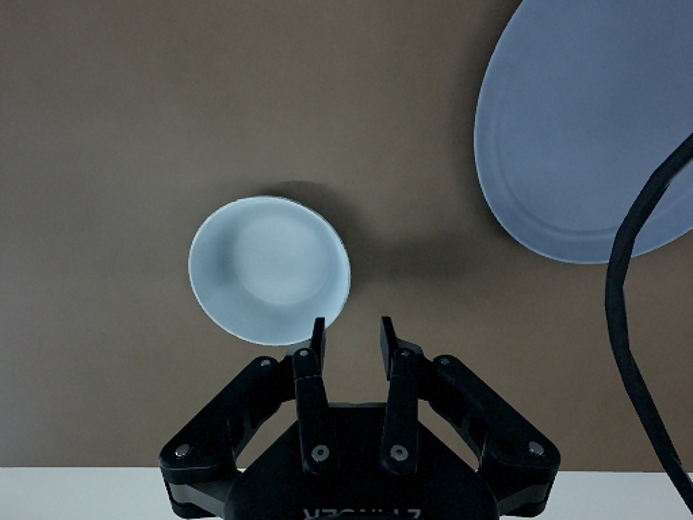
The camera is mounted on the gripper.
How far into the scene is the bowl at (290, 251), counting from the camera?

About 0.246 m.

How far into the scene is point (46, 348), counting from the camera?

About 0.279 m.

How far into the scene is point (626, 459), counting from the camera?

About 0.347 m.

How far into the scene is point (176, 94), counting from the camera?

About 0.209 m.

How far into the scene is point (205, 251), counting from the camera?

About 0.220 m.

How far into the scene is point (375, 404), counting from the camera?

About 0.119 m.

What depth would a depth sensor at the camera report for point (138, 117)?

About 0.214 m.

